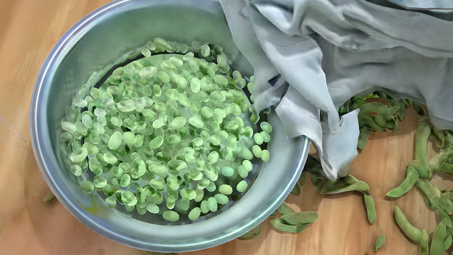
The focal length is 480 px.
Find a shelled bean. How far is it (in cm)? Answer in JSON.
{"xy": [177, 164], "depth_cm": 41.9}
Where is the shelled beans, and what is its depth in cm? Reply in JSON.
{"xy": [211, 149], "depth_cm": 45.9}
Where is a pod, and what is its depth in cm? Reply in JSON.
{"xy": [342, 185], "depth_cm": 48.7}
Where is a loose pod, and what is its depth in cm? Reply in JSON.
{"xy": [399, 192], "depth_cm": 50.3}
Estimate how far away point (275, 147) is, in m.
0.462
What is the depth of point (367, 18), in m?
0.421
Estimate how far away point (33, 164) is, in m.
0.469
